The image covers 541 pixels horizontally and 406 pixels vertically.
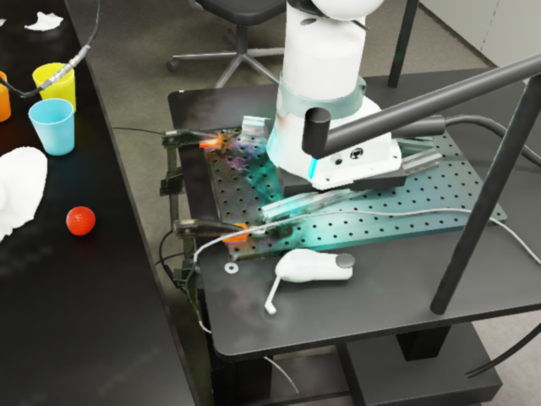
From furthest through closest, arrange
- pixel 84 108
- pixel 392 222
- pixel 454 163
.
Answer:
pixel 84 108, pixel 454 163, pixel 392 222

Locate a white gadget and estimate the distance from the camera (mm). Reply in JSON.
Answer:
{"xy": [341, 264], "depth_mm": 809}

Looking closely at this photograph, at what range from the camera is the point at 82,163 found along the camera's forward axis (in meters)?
1.08

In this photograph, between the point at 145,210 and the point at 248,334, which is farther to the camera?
the point at 145,210

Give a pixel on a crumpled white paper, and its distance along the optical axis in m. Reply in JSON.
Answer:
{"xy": [43, 24], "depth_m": 1.415}

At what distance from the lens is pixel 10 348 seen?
0.81 meters

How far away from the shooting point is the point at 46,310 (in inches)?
33.51

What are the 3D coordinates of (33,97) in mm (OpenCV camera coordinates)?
(-504, -224, 1215)

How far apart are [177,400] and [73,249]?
0.32 m

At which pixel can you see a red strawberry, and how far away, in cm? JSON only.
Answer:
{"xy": [79, 215], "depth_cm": 92.2}

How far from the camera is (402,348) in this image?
1.45m

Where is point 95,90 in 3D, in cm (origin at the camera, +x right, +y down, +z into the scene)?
(-38.1, -24.4, 124.8)

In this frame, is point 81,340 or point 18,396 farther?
point 81,340

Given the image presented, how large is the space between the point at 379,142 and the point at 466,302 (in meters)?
0.27

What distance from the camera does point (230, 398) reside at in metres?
1.44

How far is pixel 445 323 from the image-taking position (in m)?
0.80

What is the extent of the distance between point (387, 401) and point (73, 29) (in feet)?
3.90

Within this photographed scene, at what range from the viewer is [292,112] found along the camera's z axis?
0.84 metres

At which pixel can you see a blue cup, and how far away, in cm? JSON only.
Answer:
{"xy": [50, 112], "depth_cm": 108.9}

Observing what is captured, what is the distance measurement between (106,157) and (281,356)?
831 mm

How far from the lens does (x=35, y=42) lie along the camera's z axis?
1367 millimetres
